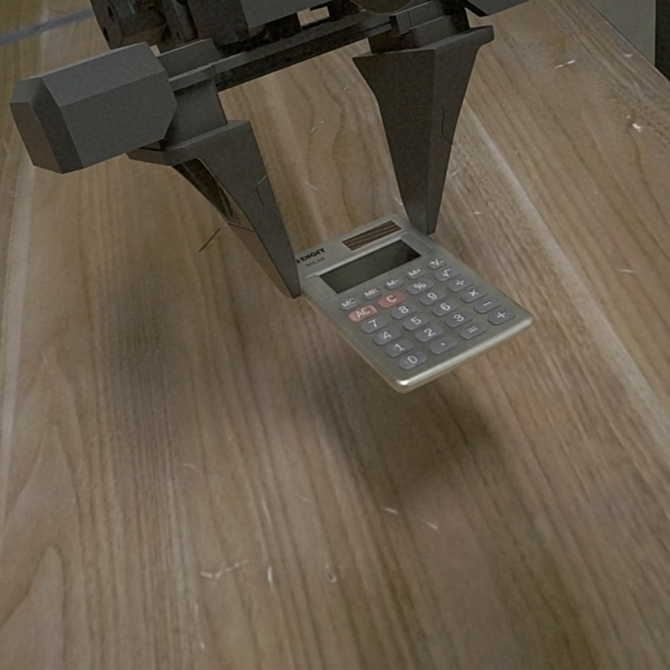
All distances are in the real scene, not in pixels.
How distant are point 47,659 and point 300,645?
3.95 inches

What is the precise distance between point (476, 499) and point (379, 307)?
9.1cm

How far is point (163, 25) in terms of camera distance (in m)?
0.345

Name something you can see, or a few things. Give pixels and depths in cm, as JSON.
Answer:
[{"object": "calculator", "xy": [412, 307], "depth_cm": 32.0}]

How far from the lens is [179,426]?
16.62 inches

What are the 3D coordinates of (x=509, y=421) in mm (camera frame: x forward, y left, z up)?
(381, -72, -36)

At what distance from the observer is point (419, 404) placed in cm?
39.9

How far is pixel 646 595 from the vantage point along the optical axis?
0.315 m

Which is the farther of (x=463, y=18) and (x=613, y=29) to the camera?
(x=613, y=29)

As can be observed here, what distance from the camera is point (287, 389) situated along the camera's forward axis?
1.389 feet

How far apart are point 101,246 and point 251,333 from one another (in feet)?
0.452

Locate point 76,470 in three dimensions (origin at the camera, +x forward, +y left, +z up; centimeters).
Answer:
(41.8, 11.8, -6.1)

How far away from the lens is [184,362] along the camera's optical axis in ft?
1.484

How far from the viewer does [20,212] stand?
1.931 feet

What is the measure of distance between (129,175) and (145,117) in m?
0.330

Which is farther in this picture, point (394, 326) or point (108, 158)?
point (394, 326)

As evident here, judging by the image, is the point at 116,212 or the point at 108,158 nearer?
the point at 108,158

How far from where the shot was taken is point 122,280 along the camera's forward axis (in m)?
0.512
